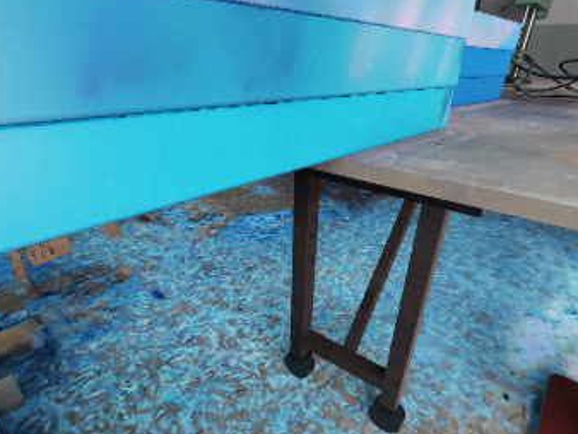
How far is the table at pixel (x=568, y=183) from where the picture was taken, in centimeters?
16.0 cm
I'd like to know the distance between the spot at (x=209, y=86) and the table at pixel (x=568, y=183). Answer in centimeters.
16.8 cm
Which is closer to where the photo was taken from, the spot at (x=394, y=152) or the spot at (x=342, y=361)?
the spot at (x=394, y=152)
